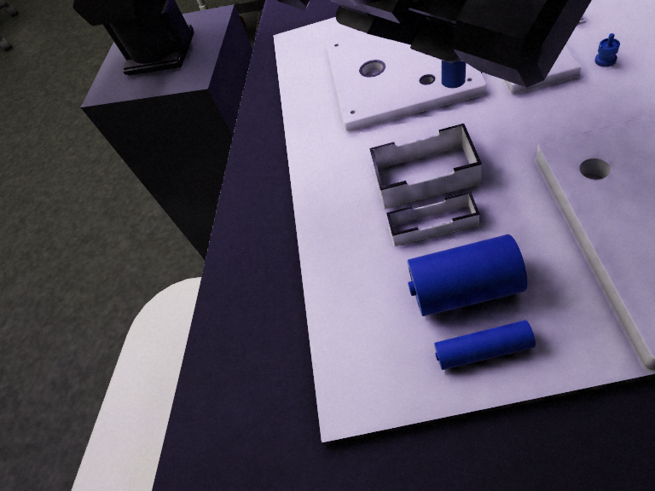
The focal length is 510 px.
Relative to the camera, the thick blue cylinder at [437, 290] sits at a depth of 0.267m.
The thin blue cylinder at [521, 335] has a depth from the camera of 0.257m.
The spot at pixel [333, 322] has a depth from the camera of 0.303m.
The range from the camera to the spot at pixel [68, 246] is 1.653m.
